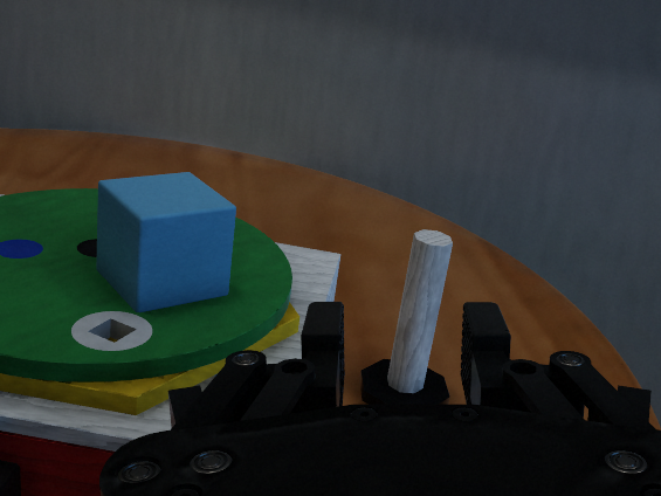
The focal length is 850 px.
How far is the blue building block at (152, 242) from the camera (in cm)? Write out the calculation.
Physical size ≈ 4.1 cm
Opposite edges: (97, 242), (232, 242)
Size in the image = 232 - 97 = 135 px
Distance = focal length × physical size / size in the image = 850 × 4.1 / 135 = 25.8 cm
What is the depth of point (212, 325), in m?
0.24
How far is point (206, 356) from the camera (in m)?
0.23
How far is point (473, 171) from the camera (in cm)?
68.0
